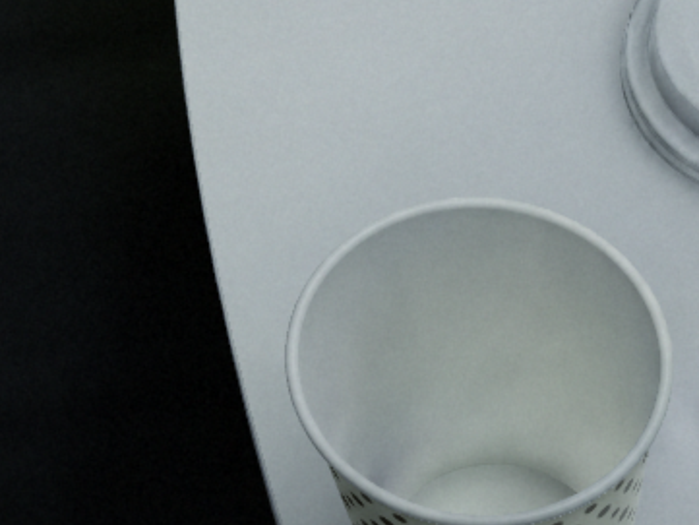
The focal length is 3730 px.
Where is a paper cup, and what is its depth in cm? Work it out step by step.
Location: (519, 372)
Opposite edges: (286, 373), (673, 373)
Size in pixels = 673 - 286 = 387 px
Actual size ≈ 8.8 cm
Distance = focal length * actual size / size in pixels = 3730 * 8.8 / 387 = 84.8 cm
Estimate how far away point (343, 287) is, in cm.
88.4
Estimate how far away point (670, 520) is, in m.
0.953
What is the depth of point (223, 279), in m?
1.009
